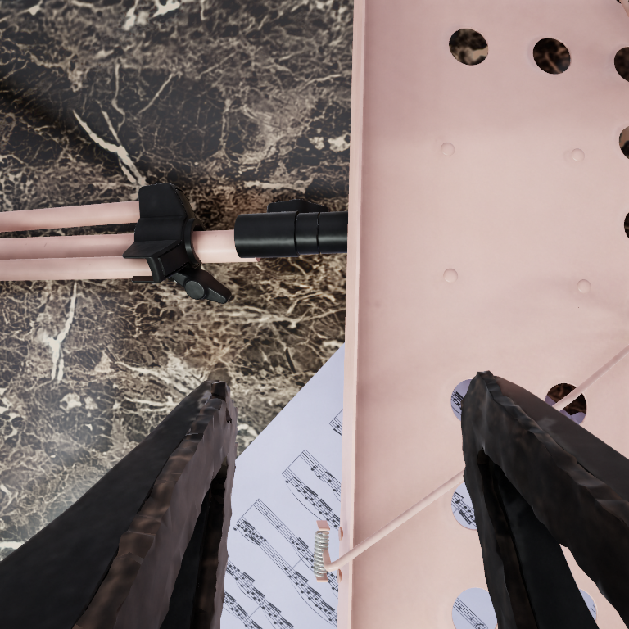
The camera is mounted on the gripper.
**Depth of pixel (x=459, y=357) from the viewer?
[A] 11.8 inches
[B] 17.3 inches
[C] 5.5 inches
[D] 8.1 inches**
D

**camera to pixel (x=209, y=165) distance pls
[A] 12.5 inches
[B] 5.7 inches
[C] 18.5 inches
[D] 8.5 inches**
A

**Can you tell how far pixel (x=322, y=359) is from the camera?
[A] 11.9 inches
[B] 25.3 inches**
A

**Give me the depth of pixel (x=111, y=111).
[A] 13.0 inches
[B] 6.3 inches**
A

